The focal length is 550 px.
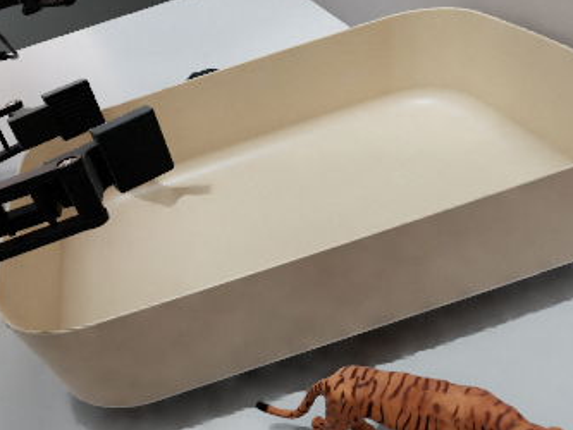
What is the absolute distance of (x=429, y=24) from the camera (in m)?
0.460

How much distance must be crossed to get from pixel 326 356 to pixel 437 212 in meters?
0.102

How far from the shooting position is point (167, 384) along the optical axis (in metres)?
0.270

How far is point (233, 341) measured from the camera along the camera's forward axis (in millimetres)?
264

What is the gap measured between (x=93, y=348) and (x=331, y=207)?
0.211 meters

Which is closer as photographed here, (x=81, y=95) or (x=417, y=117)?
(x=81, y=95)

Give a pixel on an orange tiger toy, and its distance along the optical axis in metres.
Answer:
(451, 427), 0.209 metres

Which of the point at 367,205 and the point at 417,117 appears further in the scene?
the point at 417,117

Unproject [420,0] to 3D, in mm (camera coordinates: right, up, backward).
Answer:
(119, 191, -525)

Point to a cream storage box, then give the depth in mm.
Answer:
(510, 143), 416 mm

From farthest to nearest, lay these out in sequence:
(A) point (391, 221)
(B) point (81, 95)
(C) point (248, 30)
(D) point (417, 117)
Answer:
(C) point (248, 30) → (D) point (417, 117) → (A) point (391, 221) → (B) point (81, 95)

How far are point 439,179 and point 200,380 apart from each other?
227 mm

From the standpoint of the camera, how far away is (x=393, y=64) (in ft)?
1.572

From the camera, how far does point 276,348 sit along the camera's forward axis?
277mm

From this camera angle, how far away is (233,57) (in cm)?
69.2

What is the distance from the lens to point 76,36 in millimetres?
925

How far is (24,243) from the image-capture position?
0.134 metres

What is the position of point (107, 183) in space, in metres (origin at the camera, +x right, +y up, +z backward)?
(-0.050, 0.009, -0.151)

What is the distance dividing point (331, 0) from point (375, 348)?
0.575m
